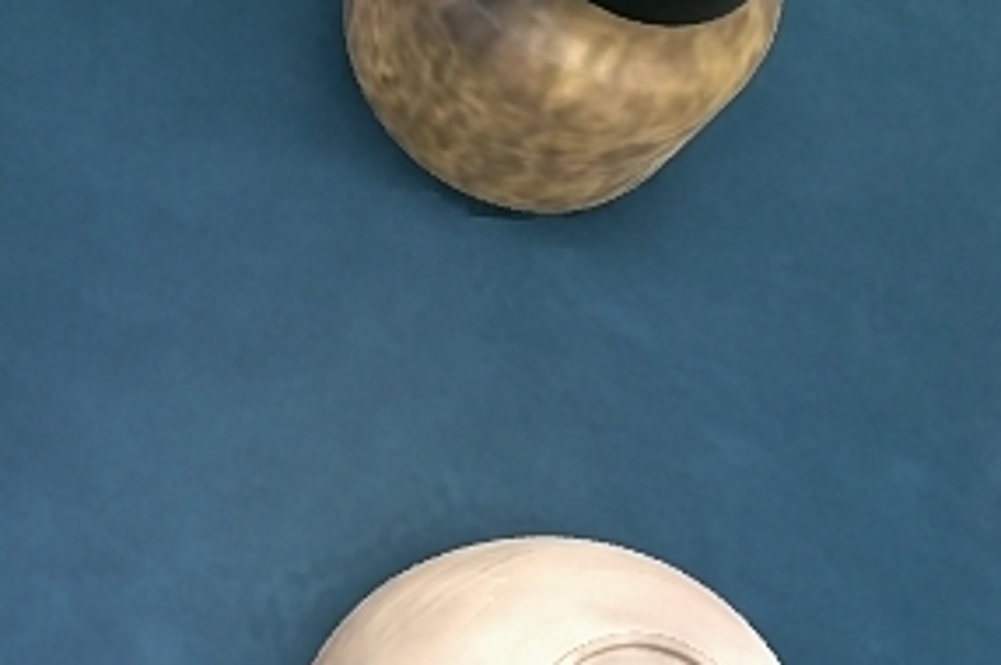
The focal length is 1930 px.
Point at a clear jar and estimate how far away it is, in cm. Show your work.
Position in the image: (495, 113)
Edge pixels: (346, 40), (731, 100)
Apparent size = √((731 − 346)² + (100 − 40)²) = 390 px
True size ≈ 8.9 cm
Distance from the camera = focal length × true size ÷ apparent size = 1930 × 8.9 ÷ 390 = 44.0 cm
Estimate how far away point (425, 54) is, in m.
0.420
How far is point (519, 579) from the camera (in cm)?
38.7
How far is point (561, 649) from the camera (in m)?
0.376
